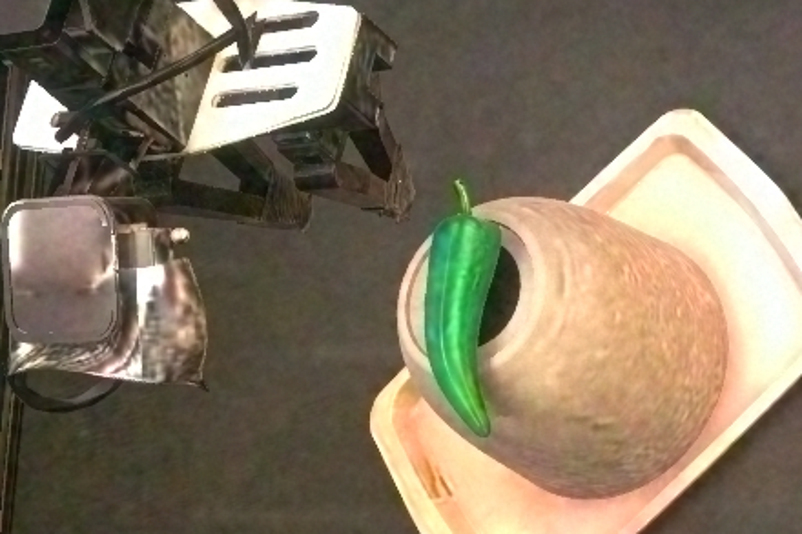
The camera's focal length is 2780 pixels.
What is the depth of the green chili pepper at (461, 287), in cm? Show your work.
True span ~ 9.2 cm
Opposite edges: (454, 409), (467, 193)
Span in pixels = sqrt((467 - 454)**2 + (409 - 193)**2) = 216 px
Distance from the camera = focal length * true span / span in pixels = 2780 * 9.2 / 216 = 118.4 cm
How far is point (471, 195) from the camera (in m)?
1.326
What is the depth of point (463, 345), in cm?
113.2
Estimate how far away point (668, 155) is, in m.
1.270
